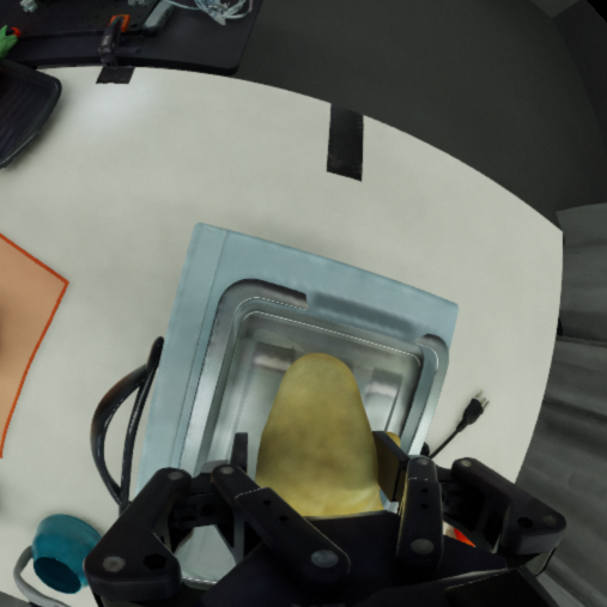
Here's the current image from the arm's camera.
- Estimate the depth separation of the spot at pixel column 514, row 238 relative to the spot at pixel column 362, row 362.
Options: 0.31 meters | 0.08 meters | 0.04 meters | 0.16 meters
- 0.31 meters
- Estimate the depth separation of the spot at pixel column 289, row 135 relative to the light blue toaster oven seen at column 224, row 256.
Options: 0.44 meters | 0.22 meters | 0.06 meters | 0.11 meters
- 0.22 meters
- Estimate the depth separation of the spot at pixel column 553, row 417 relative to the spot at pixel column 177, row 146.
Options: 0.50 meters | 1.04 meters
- 1.04 meters
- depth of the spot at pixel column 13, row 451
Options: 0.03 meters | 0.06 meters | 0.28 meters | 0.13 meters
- 0.28 meters
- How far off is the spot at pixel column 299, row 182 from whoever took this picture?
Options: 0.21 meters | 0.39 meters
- 0.39 meters
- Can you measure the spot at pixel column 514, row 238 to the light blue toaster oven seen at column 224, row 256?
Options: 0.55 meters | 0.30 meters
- 0.55 meters
